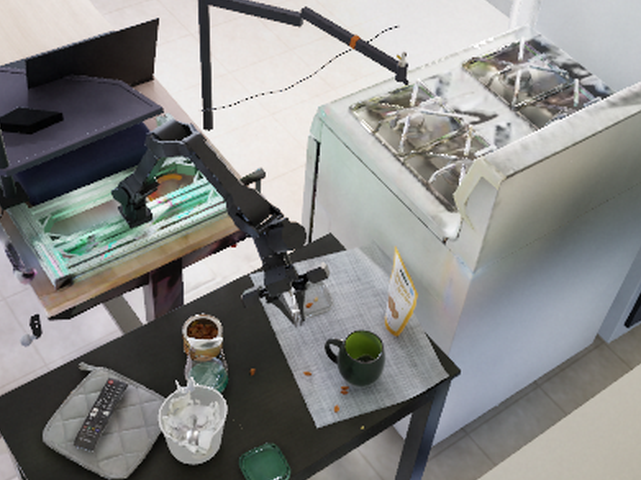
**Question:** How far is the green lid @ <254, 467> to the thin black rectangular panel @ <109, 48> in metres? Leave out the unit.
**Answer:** 1.20

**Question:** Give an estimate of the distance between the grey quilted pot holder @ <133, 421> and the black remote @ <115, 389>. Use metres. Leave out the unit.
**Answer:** 0.08

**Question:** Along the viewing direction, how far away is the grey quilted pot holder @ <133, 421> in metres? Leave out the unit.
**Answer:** 1.93

